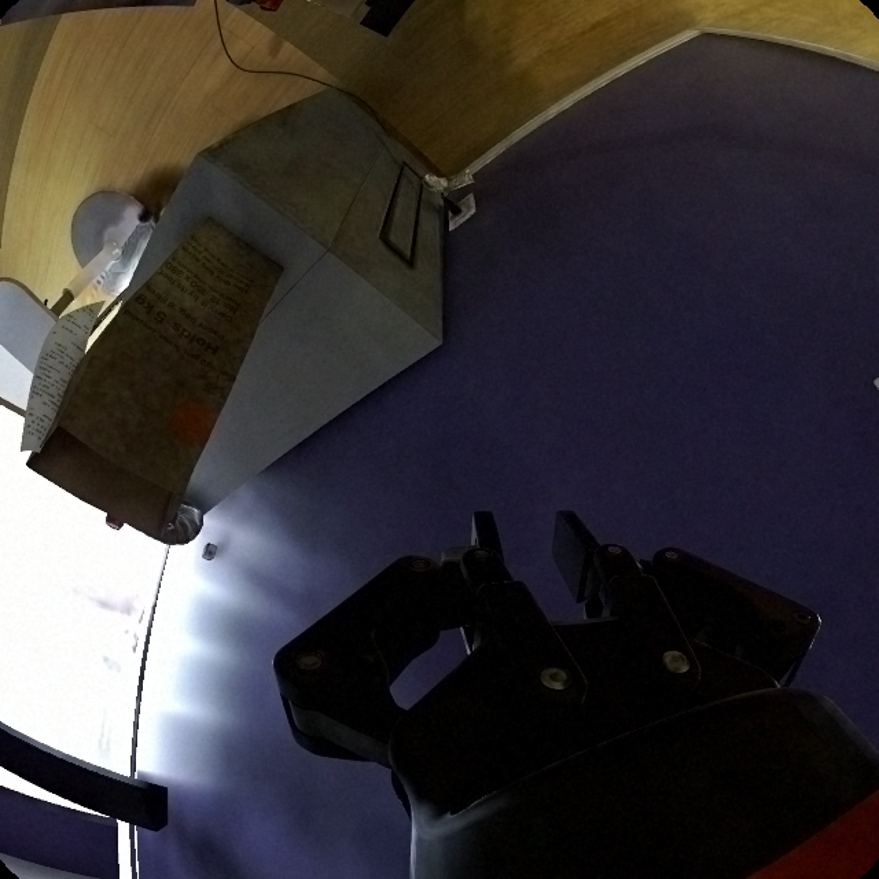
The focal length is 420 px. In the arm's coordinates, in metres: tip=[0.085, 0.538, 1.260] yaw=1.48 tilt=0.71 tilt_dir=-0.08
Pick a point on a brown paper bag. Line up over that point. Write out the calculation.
Brown paper bag: pixel (100, 423)
Where the gripper would land: (455, 102)
Error right in the image ≈ -0.317 m
Error up in the image ≈ -0.056 m
Image right, in the arm's axes = (cos(yaw), sin(yaw)) = (cos(1.48), sin(1.48)) = (0.091, 0.996)
Image up, in the arm's axes = (-sin(yaw), cos(yaw)) = (-0.996, 0.091)
Move = error right × image right + error up × image up = -0.317 × (0.091, 0.996) + (-0.056) × (-0.996, 0.091) = (0.027, -0.321) m
Goal = tip + move = (0.085, 0.538) + (0.027, -0.321) = (0.112, 0.217) m
Distance to move = √(0.027² + (-0.321)²) = 0.322 m
Lined up before moving (within 0.02 m)? 0.322 ≥ 0.02, so no
